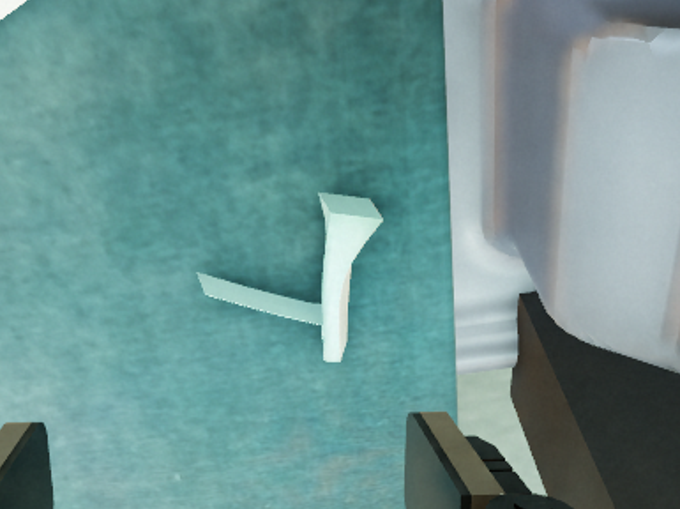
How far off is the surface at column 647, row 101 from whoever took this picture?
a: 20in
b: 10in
a
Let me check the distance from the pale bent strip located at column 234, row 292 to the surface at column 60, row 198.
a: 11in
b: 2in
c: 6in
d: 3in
d
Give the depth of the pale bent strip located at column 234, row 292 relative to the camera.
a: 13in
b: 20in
a
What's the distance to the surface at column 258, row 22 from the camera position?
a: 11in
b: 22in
a
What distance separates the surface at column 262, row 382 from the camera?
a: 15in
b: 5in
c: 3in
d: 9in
a
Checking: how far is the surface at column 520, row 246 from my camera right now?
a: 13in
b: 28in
b
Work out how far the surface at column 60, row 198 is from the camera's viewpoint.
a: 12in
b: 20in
a
